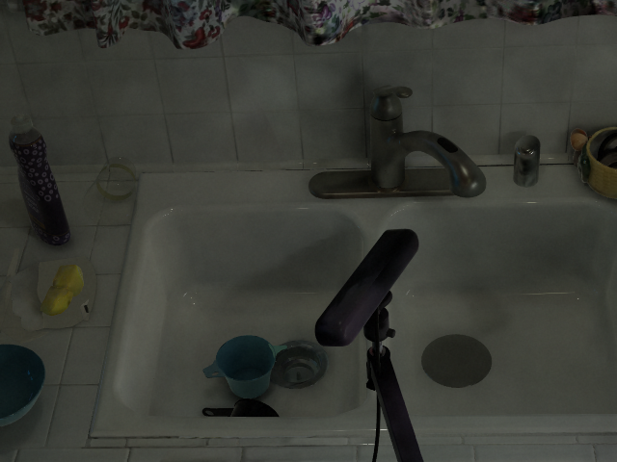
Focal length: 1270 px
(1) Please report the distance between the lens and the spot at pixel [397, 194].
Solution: 2.1 metres
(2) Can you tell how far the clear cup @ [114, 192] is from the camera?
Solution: 2.1 metres
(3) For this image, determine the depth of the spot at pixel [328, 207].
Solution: 2.1 metres
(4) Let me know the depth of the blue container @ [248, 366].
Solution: 2.1 metres
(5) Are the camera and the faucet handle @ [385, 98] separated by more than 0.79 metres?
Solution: Yes
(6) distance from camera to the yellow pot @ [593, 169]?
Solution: 2.0 metres
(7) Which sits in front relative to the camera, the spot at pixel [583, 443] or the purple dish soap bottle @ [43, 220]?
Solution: The spot at pixel [583, 443]
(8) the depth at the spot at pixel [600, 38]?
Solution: 1.9 metres
